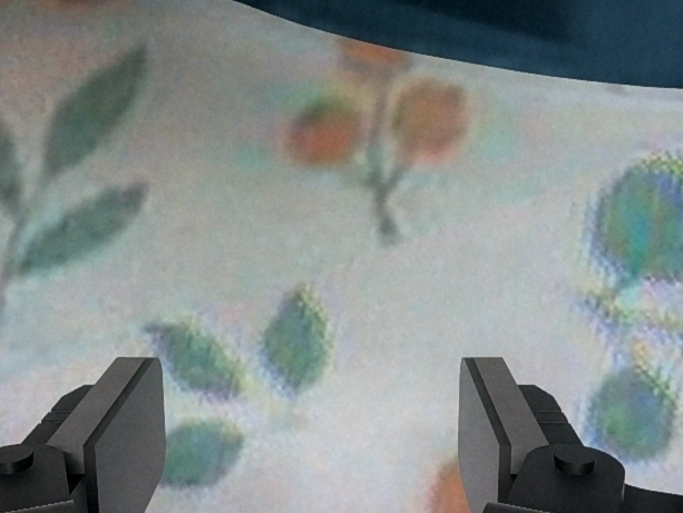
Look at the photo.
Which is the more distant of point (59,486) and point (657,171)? point (657,171)
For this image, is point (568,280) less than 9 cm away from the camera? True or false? false
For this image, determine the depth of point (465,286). 21.8 cm
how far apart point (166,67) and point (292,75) 3.4 cm
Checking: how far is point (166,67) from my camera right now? 23.2 cm
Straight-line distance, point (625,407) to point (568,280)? 3.4 cm
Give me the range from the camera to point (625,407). 21.2 cm
